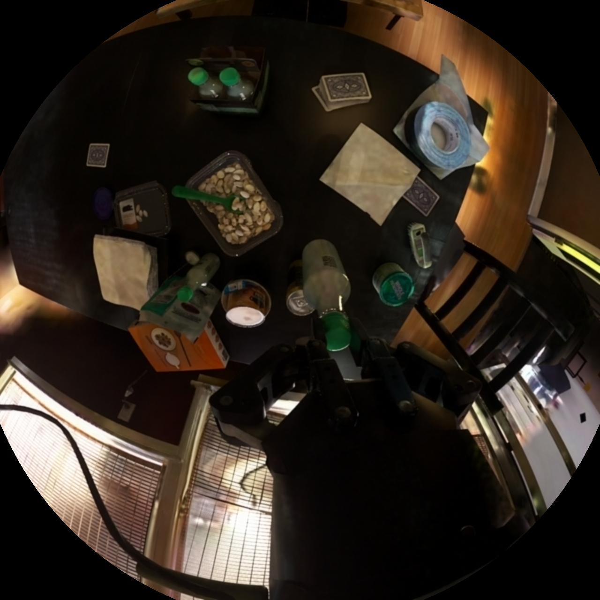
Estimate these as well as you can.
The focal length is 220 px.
- Compare the depth of the tape roll at (x=415, y=141) and the chair at (x=450, y=259); which is closer to the camera?
= tape roll
- Distance from the tape roll at (x=415, y=141) to the paper at (x=360, y=163) (inches)? Just the number.
= 5.0
- What depth does the camera see the paper at (x=360, y=163) at (inches)? Just the number.
= 15.3
